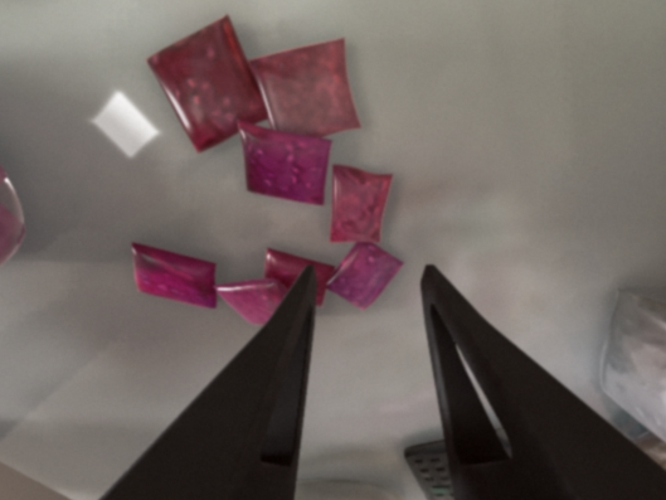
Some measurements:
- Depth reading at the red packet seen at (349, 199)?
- I'd say 13.3 cm.
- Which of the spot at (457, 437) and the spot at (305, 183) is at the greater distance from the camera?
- Farther: the spot at (305, 183)
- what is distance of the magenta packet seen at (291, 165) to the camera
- Somewhere near 12.0 cm.
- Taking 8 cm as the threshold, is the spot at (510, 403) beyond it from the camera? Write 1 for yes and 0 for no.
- 0
